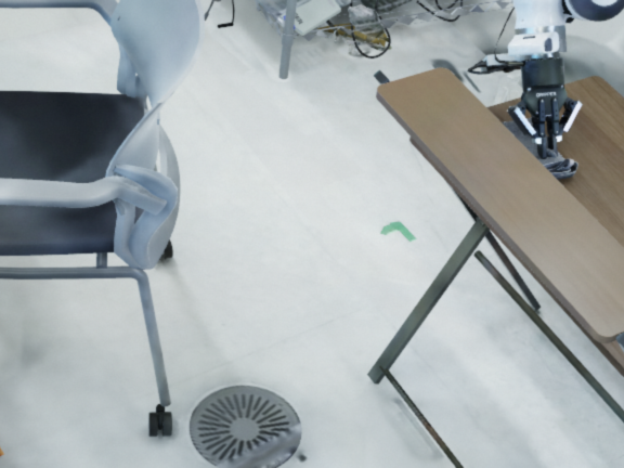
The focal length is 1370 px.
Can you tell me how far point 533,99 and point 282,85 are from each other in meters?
1.390

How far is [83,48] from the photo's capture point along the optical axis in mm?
3712

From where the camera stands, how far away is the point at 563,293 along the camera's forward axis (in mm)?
2019

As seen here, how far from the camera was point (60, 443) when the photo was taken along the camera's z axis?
2.753 meters

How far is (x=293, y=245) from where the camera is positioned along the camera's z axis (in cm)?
324.1

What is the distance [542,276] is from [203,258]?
1275mm

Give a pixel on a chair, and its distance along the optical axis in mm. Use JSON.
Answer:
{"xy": [112, 191], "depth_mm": 2334}

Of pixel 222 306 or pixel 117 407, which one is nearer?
pixel 117 407

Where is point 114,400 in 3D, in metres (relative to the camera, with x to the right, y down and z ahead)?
(-0.408, 0.343, 2.847)

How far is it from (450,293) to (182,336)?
25.02 inches

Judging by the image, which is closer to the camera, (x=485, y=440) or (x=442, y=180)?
(x=485, y=440)

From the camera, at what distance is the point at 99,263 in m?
2.508

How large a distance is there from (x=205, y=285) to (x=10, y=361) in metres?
0.473

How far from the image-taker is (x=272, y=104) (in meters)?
3.622

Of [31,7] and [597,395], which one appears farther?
[597,395]

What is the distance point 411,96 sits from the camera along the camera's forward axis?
7.604 feet

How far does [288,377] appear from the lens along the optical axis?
9.651 ft

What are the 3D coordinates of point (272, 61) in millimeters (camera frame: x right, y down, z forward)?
(-108, -473, 3762)
